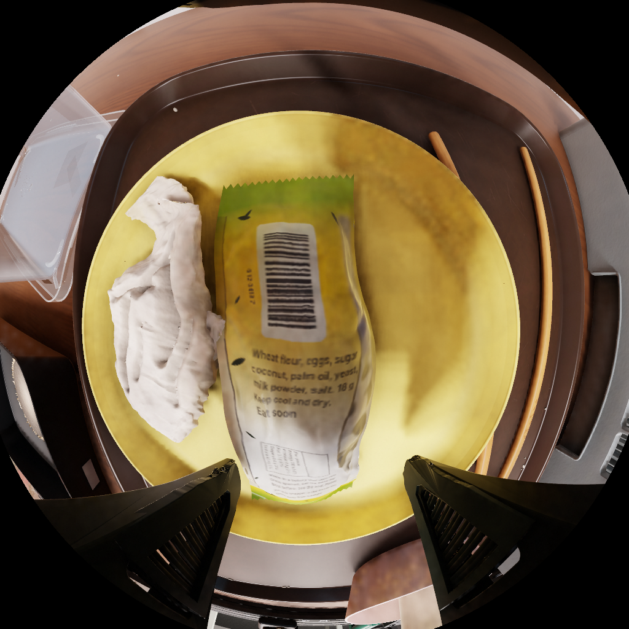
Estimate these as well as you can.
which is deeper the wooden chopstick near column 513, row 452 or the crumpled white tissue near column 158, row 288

The wooden chopstick

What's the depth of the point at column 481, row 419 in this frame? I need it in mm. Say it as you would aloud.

Seventy-seven millimetres

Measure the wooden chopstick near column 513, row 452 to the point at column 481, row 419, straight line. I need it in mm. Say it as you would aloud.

Sixty-nine millimetres

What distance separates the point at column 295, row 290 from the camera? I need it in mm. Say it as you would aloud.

Sixty-two millimetres

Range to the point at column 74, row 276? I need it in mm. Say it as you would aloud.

Seventy-one millimetres

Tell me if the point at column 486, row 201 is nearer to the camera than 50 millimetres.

No

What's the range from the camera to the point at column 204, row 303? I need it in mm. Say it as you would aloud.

Seventy-four millimetres

